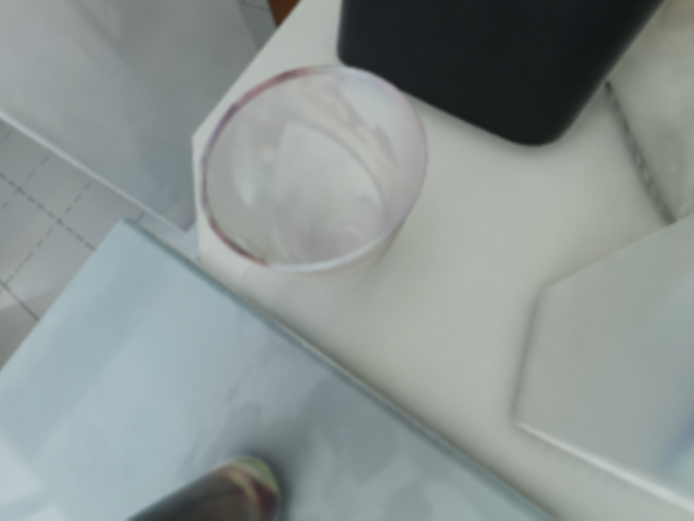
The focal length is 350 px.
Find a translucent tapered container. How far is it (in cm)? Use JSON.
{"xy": [290, 145], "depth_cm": 21.5}
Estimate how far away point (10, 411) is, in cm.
28.6
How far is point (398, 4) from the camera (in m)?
0.259
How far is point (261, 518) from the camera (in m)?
0.187
